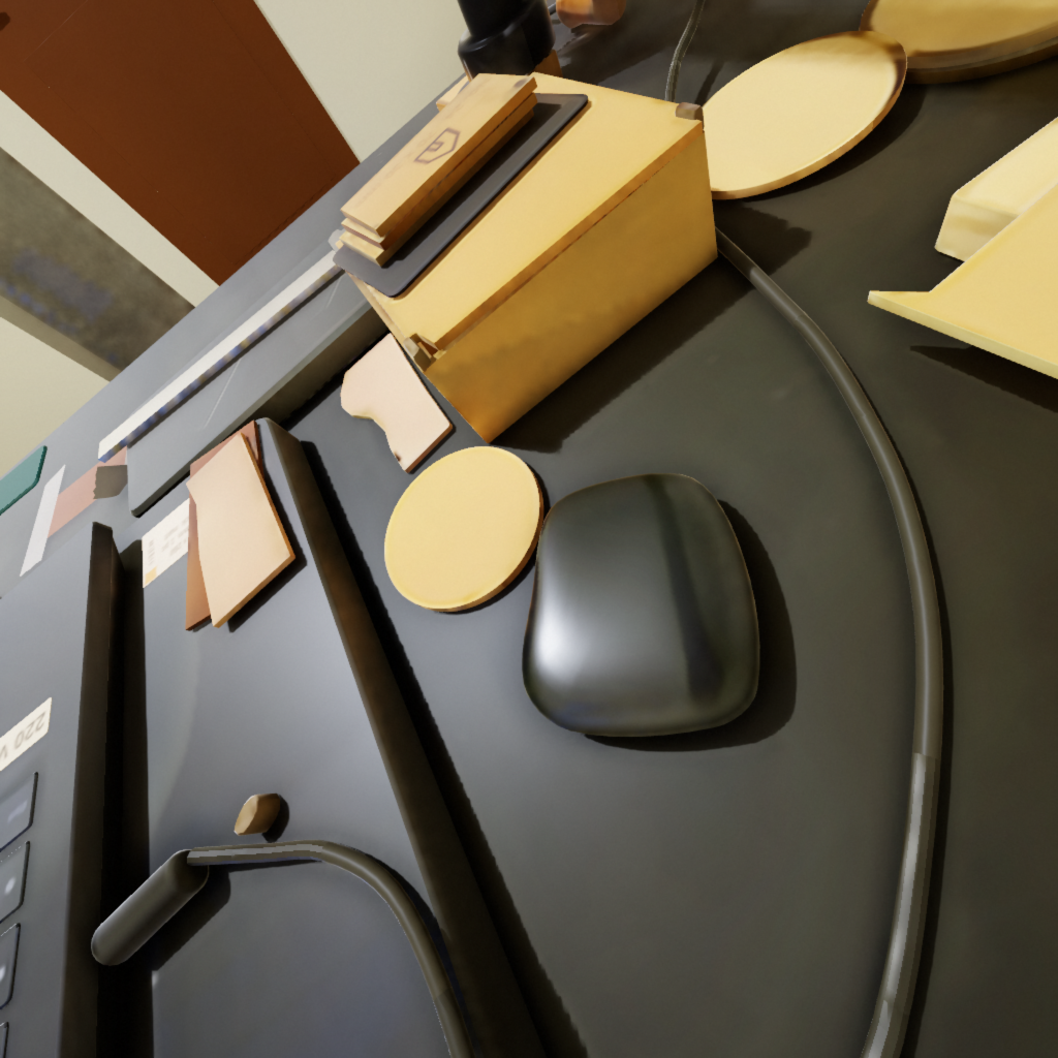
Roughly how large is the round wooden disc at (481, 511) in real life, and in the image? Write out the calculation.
True span ≈ 5.5 cm
Opposite edges: (400, 593), (527, 466)
Span in the image = √((527 - 400)² + (593 - 466)²) = 180 px
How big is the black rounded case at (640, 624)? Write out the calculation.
True span ≈ 5.9 cm
Opposite edges: (640, 474), (640, 736)
Span in the image = 736 - 474 = 262 px
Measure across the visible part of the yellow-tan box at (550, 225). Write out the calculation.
True span ≈ 9.9 cm
Opposite edges: (402, 346), (698, 105)
Span in the image = √((698 - 402)² + (346 - 105)²) = 382 px
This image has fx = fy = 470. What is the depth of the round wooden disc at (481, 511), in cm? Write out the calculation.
Depth = focal length · true span / span in the image = 470 · 5.5 / 180 = 14.4 cm
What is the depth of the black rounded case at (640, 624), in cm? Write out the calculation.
Depth = focal length · true span / span in the image = 470 · 5.9 / 262 = 10.6 cm
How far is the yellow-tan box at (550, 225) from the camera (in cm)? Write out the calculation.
Depth = focal length · true span / span in the image = 470 · 9.9 / 382 = 12.2 cm
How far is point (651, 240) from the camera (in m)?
0.137
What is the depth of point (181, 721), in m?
0.138
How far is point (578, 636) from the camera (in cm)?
10.3
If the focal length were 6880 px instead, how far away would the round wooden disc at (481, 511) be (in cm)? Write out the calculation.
Depth = focal length · true span / span in the image = 6880 · 5.5 / 180 = 210.2 cm
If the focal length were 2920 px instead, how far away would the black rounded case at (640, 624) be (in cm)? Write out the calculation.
Depth = focal length · true span / span in the image = 2920 · 5.9 / 262 = 65.8 cm
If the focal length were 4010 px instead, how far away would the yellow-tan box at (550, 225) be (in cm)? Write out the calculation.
Depth = focal length · true span / span in the image = 4010 · 9.9 / 382 = 103.9 cm
